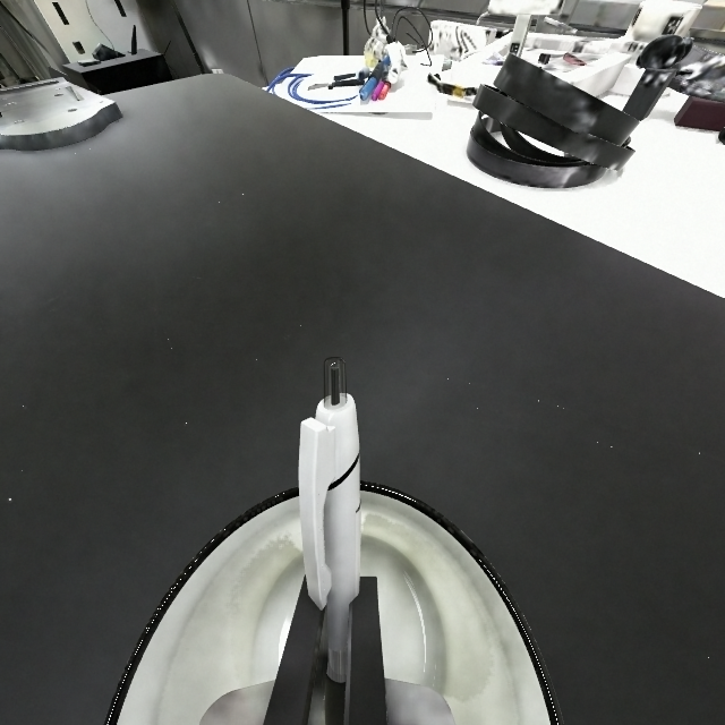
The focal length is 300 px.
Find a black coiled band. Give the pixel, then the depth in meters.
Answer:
(546, 177), 0.387 meters

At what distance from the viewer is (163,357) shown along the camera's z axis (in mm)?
220

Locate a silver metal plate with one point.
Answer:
[41, 101]

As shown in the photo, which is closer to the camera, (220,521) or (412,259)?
(220,521)

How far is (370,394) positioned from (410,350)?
48 mm

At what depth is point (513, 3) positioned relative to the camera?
56.8 centimetres

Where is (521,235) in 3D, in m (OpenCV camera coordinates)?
(0.161, -0.129, 0.300)

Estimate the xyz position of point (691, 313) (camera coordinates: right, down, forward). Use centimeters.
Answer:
(26.6, -4.0, 23.9)

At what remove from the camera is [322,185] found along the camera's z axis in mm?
361

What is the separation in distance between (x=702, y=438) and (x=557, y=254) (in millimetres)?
182

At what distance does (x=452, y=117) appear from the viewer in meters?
0.55

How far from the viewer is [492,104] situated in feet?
1.26

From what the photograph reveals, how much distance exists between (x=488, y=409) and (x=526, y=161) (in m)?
0.39

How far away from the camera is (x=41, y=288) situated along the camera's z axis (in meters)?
0.26

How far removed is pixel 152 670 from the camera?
0.07 m

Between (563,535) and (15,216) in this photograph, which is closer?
(563,535)

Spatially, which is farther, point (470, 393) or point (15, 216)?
point (15, 216)

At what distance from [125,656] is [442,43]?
1181 millimetres

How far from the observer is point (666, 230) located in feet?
1.13
